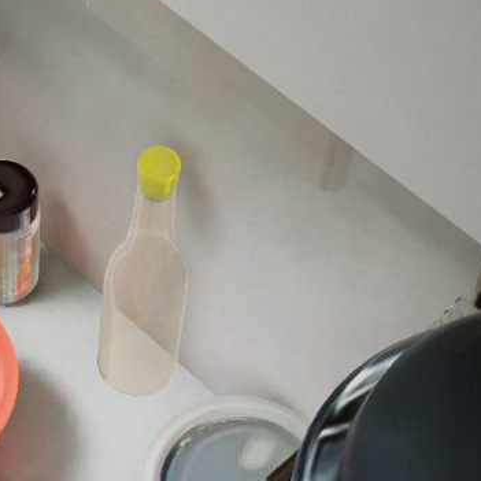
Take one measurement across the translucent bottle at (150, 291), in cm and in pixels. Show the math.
Physical size: about 6.0 cm
Opposite edges: (102, 286), (186, 296)
Size in the image = sqrt((186 - 102)^2 + (296 - 286)^2) = 85 px
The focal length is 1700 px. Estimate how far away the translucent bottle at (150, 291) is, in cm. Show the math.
Depth = focal length * physical size / size in the image = 1700 * 6.0 / 85 = 120.0 cm
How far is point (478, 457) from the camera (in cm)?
68.7
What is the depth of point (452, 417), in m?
0.700
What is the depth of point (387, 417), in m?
0.716
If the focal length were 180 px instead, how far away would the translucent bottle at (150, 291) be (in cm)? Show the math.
Depth = focal length * physical size / size in the image = 180 * 6.0 / 85 = 12.7 cm
